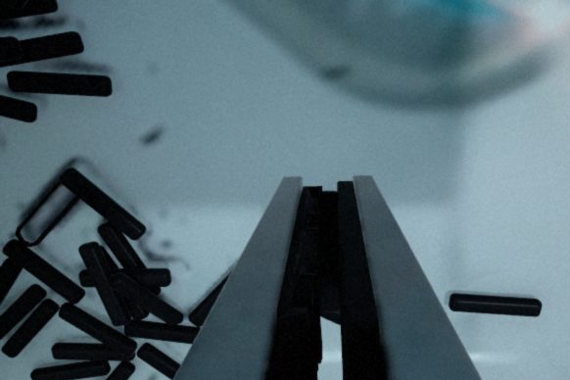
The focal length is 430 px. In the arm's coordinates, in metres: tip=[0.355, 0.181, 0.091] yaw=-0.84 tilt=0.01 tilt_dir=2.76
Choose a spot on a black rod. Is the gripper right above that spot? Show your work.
Black rod: at (42, 265)
Where the gripper would land: (329, 179)
Gap right in the image ≈ -0.084 m
Gap up in the image ≈ -0.024 m
Image right, in the arm's axes = (cos(yaw), sin(yaw)) = (cos(-0.84), sin(-0.84)) = (0.667, -0.745)
Image up, in the arm's axes = (-sin(yaw), cos(yaw)) = (0.745, 0.667)
Move = gap right × image right + gap up × image up = -0.084 × (0.667, -0.745) + (-0.024) × (0.745, 0.667) = (-0.074, 0.047) m
Target = tip + move = (0.355, 0.181) + (-0.074, 0.047) = (0.281, 0.228) m
Distance to move = √((-0.074)² + 0.047²) = 0.088 m
Lined up (within 0.02 m)? 0.088 ≥ 0.02, so no
